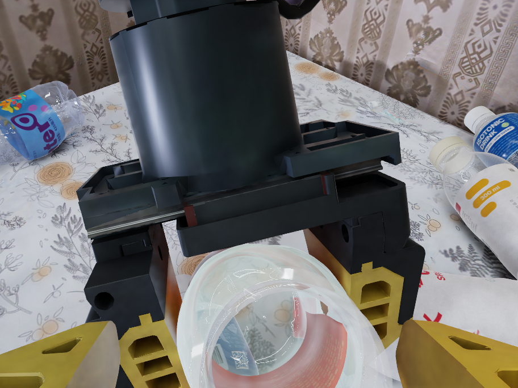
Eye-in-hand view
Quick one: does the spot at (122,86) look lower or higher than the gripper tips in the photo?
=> higher
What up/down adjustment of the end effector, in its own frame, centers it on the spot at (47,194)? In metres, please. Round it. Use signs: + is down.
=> 0.15
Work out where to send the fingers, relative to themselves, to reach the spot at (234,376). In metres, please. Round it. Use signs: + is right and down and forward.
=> 0.00, 0.11, 0.07
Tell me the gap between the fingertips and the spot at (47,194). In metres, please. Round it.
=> 0.41
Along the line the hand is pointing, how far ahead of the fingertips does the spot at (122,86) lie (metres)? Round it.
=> 0.07
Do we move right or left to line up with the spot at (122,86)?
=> left
